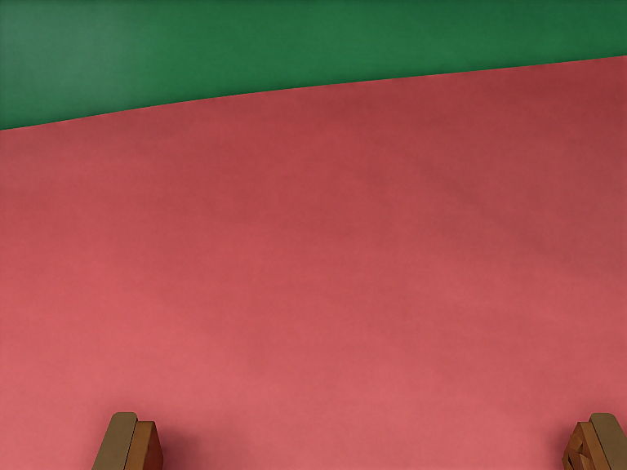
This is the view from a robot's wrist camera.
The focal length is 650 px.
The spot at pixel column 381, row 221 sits 14.4 cm from the camera.
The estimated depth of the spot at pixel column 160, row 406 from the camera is 12.7 cm.
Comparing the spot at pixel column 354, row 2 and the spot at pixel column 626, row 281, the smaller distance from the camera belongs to the spot at pixel column 626, row 281.
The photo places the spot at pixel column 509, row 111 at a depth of 15.7 cm.
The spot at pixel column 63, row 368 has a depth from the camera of 13.0 cm.
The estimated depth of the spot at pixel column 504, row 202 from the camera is 14.6 cm.
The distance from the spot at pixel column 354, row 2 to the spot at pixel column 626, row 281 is 10.1 cm.
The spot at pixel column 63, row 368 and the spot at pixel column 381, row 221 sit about 7.3 cm from each other.
